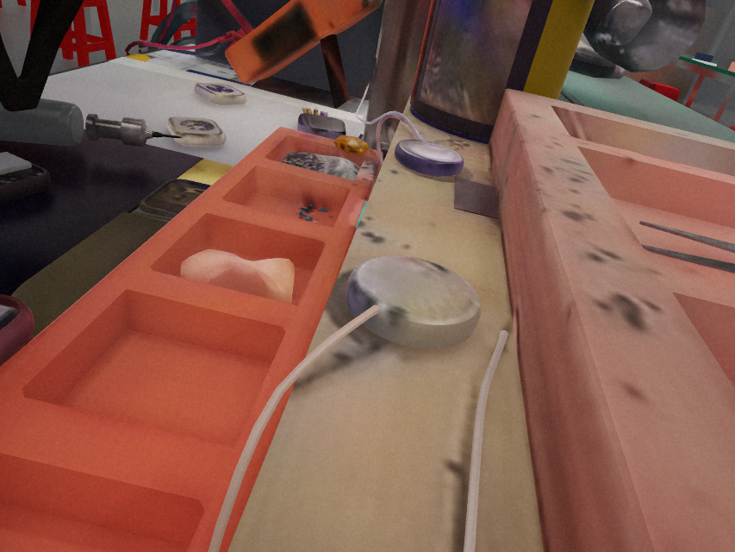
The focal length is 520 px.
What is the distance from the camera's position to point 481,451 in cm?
10.4

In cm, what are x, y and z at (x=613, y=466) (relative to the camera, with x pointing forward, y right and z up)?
(6.4, 3.1, -2.4)

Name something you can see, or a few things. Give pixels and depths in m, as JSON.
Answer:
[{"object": "orange multimeter", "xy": [302, 23], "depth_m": 0.540}, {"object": "white charger puck", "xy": [432, 296], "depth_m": 0.139}]

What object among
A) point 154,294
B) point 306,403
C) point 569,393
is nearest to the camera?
point 569,393

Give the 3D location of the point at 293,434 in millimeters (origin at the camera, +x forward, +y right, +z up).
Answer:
(101, -14, -31)

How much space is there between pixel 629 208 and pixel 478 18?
0.150 metres

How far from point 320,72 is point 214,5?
148 millimetres

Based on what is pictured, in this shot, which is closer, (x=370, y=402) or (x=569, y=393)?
(x=569, y=393)

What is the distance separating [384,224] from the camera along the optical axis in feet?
0.629

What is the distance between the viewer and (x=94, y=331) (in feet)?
0.582

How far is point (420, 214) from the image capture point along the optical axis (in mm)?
207

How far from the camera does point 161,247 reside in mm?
222

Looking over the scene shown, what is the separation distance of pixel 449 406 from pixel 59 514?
4.10 inches

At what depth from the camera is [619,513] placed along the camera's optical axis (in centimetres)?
6.0

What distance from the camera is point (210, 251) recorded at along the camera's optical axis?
223 millimetres

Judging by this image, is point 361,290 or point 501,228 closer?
point 361,290

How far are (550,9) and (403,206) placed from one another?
0.528ft

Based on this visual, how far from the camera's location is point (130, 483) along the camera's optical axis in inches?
5.07
